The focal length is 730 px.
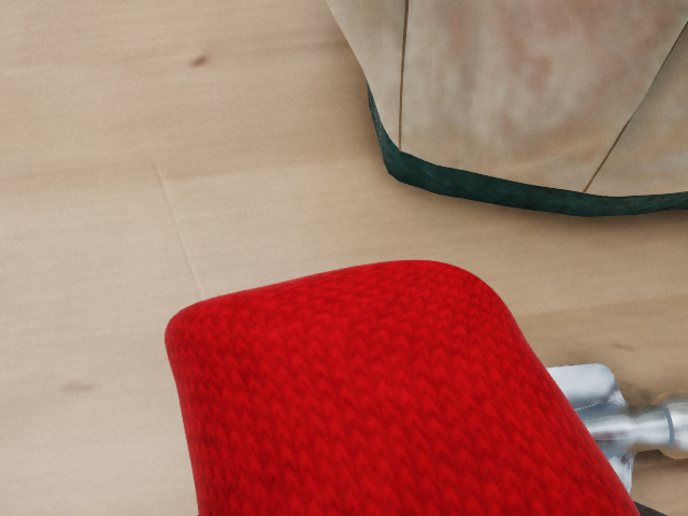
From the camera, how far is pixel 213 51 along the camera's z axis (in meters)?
0.223

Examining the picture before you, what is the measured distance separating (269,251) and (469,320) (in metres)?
0.121

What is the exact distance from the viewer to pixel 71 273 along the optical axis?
196 mm

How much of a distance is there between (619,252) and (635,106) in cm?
6.1

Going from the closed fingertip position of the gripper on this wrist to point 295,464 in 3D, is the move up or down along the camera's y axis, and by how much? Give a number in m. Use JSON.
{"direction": "up", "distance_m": 0.019}

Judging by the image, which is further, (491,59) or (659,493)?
(659,493)

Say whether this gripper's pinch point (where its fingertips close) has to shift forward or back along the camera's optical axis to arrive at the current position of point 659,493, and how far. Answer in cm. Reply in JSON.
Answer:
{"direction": "forward", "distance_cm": 6.6}

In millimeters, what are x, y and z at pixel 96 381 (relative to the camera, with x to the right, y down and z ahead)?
(-62, 31, 185)

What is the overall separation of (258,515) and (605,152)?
0.121m

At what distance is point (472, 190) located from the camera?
19.7 centimetres

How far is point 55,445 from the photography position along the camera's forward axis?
7.03 inches

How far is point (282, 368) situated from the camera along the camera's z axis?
0.257ft

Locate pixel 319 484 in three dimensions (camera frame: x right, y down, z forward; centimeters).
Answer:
(-0.2, 2.2, 7.2)

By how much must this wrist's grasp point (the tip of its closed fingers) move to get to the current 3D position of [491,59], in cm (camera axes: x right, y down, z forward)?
(1.8, -7.7, 3.4)

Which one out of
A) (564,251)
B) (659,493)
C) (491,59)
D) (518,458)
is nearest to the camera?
(518,458)

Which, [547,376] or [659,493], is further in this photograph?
[659,493]

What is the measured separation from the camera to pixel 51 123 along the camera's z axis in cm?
21.5

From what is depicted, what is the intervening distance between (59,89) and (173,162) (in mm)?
45

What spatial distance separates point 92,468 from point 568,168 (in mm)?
133

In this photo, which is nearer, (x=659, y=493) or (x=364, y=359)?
(x=364, y=359)

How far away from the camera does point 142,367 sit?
0.186 meters

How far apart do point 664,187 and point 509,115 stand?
0.053 m

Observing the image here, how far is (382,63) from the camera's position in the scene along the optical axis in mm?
170

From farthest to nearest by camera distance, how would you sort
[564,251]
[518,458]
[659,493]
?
[564,251]
[659,493]
[518,458]

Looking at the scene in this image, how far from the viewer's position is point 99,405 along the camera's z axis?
18.2cm

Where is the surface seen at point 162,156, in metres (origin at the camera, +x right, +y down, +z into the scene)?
(-0.052, -0.029, 0.210)

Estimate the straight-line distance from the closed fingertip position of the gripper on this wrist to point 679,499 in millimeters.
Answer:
95
